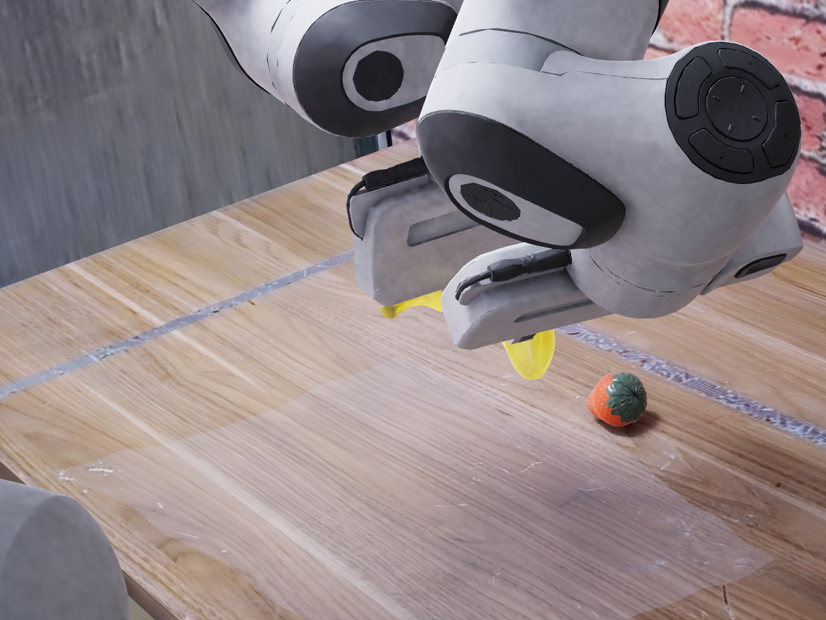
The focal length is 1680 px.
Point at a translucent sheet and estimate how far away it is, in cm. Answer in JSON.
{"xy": [537, 544], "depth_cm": 118.6}
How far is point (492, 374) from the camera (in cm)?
142.5
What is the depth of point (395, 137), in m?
2.165
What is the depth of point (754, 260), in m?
0.911
